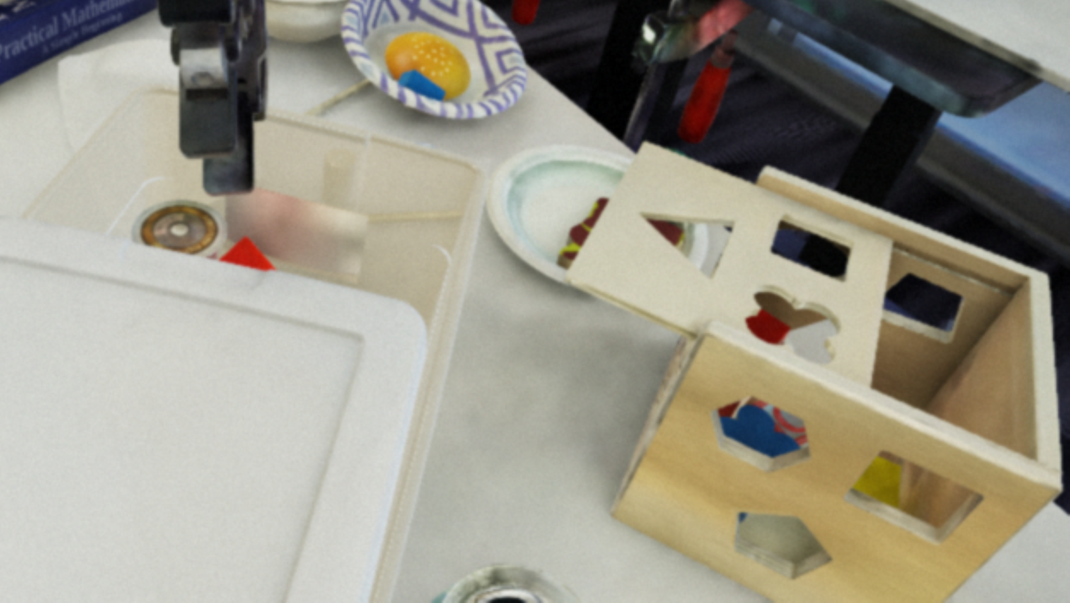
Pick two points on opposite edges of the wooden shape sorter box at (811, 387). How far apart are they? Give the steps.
True span ≈ 19.4 cm
Edge pixels: (736, 582), (880, 210)
Apparent span = sqrt((880 - 736)^2 + (582 - 210)^2) = 399 px
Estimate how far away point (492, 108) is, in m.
0.685
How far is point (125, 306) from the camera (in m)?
0.366
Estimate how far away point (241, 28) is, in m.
0.378
